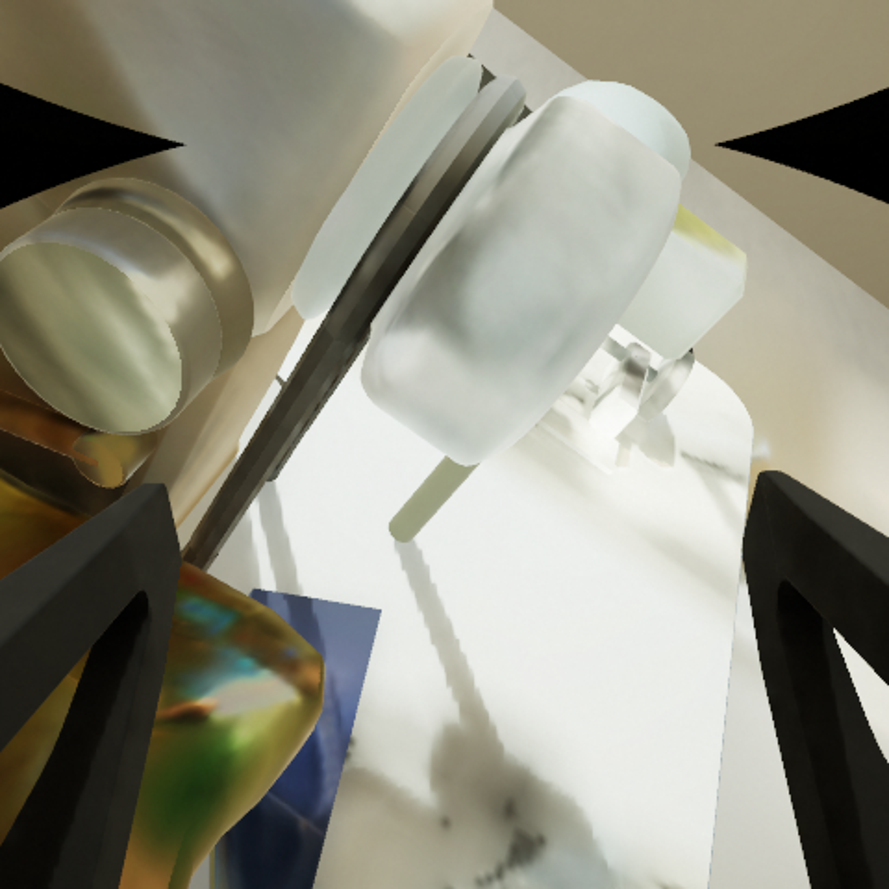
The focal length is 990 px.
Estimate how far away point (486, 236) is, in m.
0.207
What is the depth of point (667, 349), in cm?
30.7
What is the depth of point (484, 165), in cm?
22.3
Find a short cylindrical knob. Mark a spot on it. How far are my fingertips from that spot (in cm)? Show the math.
Where the fingertips would meet: at (459, 515), depth ≈ 13.4 cm
Short cylindrical knob: at (93, 284), depth ≈ 20.3 cm
Ahead = object depth - fingertip depth = 20.3 - 13.4 = 6.9 cm
Right of the fingertips ≈ -7.4 cm
Down from the fingertips ≈ -4.2 cm
Distance = √(ahead² + right² + down²) = √(6.9² + (-7.4)² + (-4.2)²) = 11.0 cm
